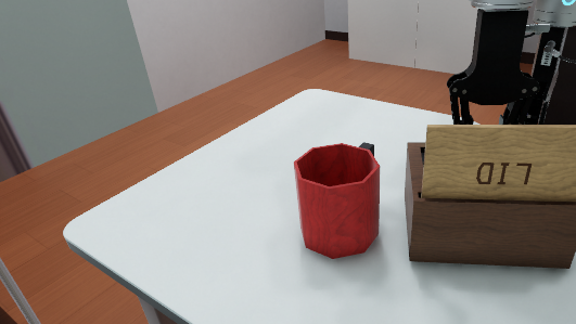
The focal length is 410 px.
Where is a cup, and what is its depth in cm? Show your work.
Position in the image: (329, 183)
Edges: (334, 144), (346, 256)
Span in the image = √((346 - 334)² + (256 - 144)²) = 113 px
Real span ≈ 13.4 cm
Depth = focal length × real span / span in the image = 410 × 13.4 / 113 = 48.6 cm
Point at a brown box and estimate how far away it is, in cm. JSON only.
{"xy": [561, 232], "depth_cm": 41.9}
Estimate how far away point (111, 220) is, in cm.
56.1
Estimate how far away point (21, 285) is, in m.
1.480
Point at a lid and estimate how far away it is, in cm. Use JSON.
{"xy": [497, 169], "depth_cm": 39.9}
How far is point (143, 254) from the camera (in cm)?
50.0
